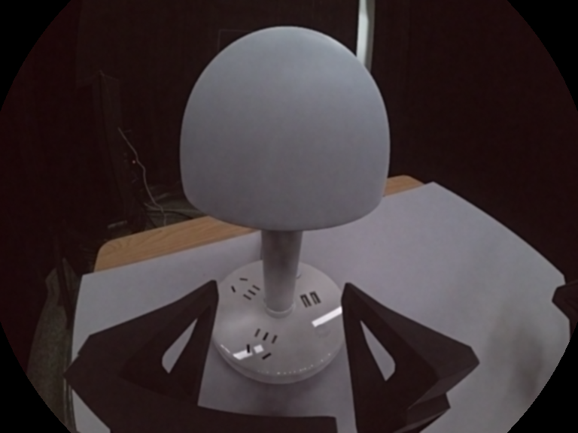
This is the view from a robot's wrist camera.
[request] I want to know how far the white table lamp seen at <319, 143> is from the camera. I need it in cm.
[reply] The camera is 4.7 centimeters from the white table lamp seen at <319, 143>.
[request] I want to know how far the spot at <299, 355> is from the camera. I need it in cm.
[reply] The camera is 12.2 centimeters from the spot at <299, 355>.
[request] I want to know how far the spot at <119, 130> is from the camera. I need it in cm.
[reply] The camera is 110.7 centimeters from the spot at <119, 130>.
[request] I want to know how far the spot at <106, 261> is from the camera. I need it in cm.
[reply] The camera is 22.5 centimeters from the spot at <106, 261>.
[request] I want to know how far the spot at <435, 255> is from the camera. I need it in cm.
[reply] The camera is 25.6 centimeters from the spot at <435, 255>.
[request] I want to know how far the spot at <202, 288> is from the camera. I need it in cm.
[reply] The camera is 9.1 centimeters from the spot at <202, 288>.
